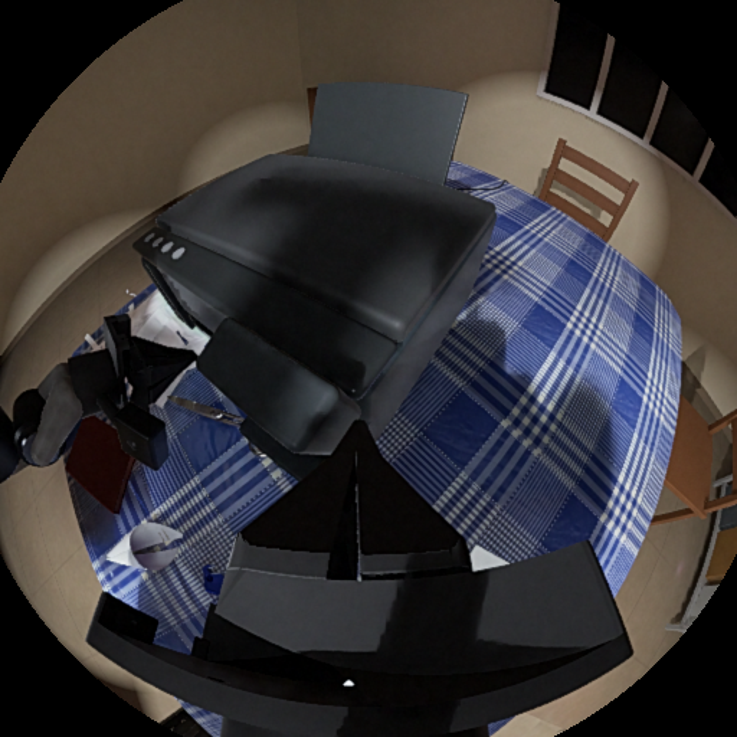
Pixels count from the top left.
Query: What's the distance to the chair at 577,187 from the camera position?
a) 166.0cm
b) 351.4cm
c) 744.1cm
d) 78.4cm
Result: d
Query: What's the range from the camera to the surface at 261,192?
a) 24.7cm
b) 11.5cm
Result: a
Query: Please report the distance between the lens and the steel scissors at 213,412.
a) 135.1cm
b) 14.1cm
c) 63.6cm
d) 29.9cm
Result: d
